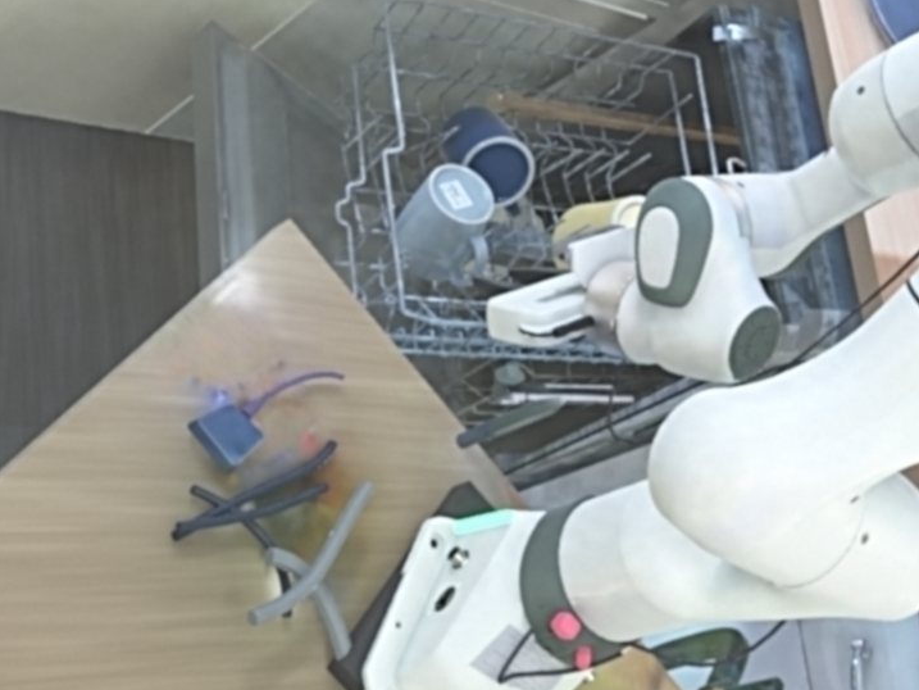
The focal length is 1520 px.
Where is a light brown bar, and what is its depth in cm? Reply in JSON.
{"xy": [494, 101], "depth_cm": 177.4}
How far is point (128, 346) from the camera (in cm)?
200.5
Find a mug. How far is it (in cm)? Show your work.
Location: (435, 252)
Endpoints: (437, 280), (449, 164)
Apparent size = √((449 - 437)² + (280 - 164)²) = 117 px
True size ≈ 12.4 cm
Depth = focal length × true size / apparent size = 1520 × 12.4 / 117 = 161.1 cm
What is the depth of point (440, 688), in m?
1.135
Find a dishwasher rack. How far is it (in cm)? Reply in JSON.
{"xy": [501, 235], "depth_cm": 174.8}
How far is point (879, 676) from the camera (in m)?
1.545
